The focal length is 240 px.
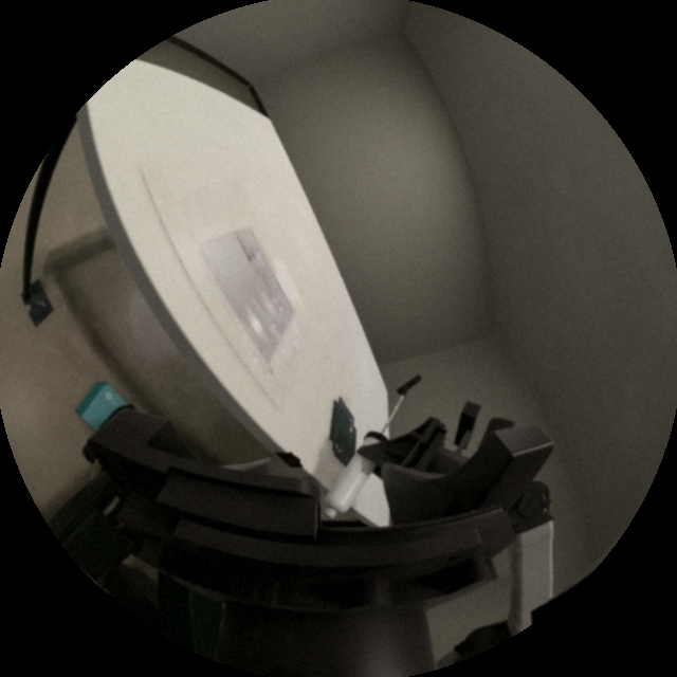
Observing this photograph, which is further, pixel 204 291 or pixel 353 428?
pixel 353 428

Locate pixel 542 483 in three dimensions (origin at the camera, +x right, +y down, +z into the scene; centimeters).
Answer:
(25.0, 17.9, 17.6)

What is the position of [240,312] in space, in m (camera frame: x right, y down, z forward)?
(-0.125, -0.033, 0.286)

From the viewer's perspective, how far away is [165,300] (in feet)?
0.594

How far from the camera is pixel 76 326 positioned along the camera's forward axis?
451 millimetres

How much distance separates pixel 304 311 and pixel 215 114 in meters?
0.468

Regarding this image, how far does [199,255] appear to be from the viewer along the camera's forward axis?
231 millimetres

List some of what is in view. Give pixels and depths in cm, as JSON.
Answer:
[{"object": "air pump", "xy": [342, 495], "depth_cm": 26.7}, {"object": "teal carton", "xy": [104, 399], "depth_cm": 48.6}, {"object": "dark cross-shaped sheet", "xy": [345, 454], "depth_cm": 47.7}, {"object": "clear plastic sheet", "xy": [244, 303], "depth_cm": 29.9}]

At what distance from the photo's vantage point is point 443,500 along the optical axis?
64 millimetres

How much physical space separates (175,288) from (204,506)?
230 millimetres

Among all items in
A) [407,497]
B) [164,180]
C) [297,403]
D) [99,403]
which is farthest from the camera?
[99,403]

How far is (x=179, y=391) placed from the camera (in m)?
0.847

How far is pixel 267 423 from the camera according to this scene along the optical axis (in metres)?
0.281

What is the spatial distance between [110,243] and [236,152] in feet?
2.544

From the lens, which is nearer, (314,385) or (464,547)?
(464,547)

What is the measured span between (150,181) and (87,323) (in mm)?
758

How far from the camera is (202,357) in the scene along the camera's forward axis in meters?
0.214

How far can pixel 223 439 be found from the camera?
39.40 inches
